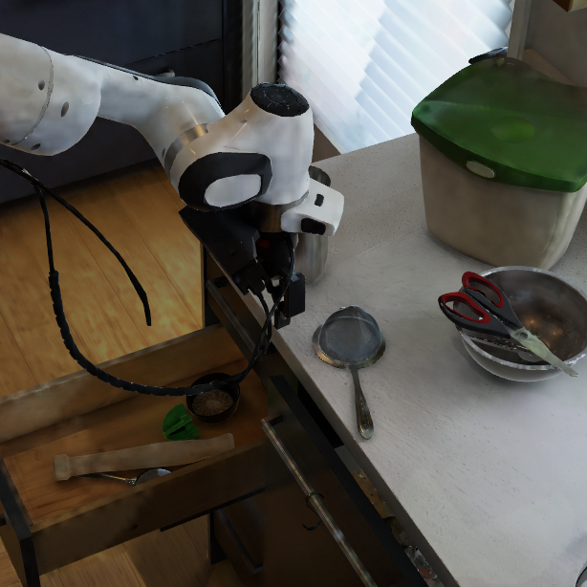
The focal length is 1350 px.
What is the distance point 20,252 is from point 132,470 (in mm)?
1396

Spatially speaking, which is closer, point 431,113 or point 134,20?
point 431,113

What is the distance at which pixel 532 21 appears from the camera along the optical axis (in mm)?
2243

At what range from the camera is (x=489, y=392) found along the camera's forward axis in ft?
5.997

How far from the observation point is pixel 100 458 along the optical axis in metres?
2.084

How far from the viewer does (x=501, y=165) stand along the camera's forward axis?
1.848m

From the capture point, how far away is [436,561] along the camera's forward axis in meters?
1.638

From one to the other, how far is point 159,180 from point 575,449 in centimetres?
205.7

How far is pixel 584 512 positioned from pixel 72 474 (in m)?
0.808

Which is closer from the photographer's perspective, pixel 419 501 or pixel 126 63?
pixel 419 501

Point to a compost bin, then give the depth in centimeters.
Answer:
(510, 173), 184.9 centimeters

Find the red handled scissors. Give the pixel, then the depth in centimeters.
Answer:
[499, 311], 181.8 centimeters

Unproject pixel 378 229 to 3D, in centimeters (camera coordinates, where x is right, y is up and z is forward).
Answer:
(13.0, 9.8, 207.1)

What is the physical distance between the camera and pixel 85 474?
2100 mm

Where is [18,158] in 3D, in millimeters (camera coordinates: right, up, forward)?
(-672, 331, 3299)

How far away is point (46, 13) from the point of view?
308.2 centimetres

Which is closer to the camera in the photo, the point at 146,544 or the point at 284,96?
the point at 284,96

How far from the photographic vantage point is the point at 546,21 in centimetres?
220.7

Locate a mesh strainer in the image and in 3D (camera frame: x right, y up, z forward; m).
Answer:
(363, 336), at (0.096, -0.059, 1.844)

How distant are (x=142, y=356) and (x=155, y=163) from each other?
1533 millimetres
